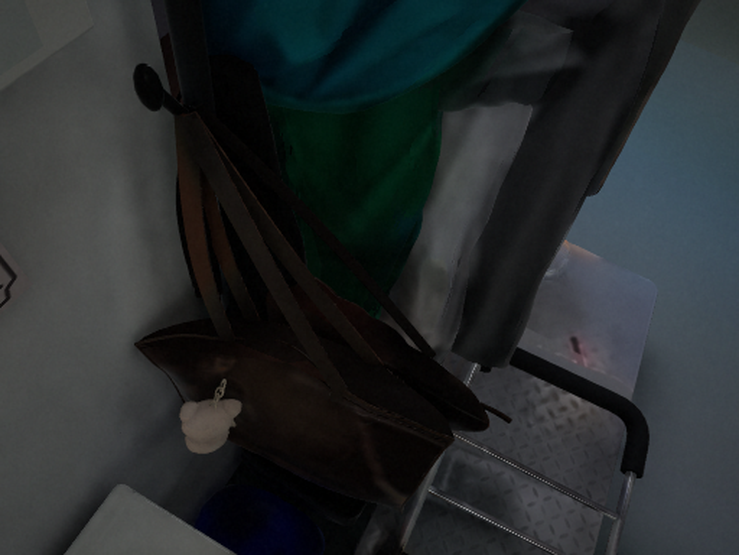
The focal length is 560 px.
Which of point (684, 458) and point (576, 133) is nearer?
point (576, 133)

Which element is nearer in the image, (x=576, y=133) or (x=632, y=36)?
(x=632, y=36)

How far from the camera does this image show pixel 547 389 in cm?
147.6

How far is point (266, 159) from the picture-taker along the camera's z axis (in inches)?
18.84

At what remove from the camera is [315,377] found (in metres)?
0.599

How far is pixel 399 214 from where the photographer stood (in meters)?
0.608

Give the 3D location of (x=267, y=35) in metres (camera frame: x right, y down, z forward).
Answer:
(-0.074, -0.176, 0.409)

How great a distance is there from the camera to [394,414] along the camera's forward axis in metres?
0.566

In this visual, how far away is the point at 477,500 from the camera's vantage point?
4.294 ft

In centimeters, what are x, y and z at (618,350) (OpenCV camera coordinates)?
(69.4, 20.3, 156.4)

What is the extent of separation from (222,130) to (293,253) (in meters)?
0.118

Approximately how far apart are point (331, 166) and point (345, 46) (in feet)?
0.502

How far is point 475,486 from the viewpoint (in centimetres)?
132.5

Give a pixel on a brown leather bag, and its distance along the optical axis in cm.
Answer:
(368, 431), 61.7 cm

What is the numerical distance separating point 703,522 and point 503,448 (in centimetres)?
67.2

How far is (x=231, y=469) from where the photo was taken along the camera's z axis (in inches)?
55.50

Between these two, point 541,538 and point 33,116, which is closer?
point 33,116

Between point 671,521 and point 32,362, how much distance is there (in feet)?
5.442
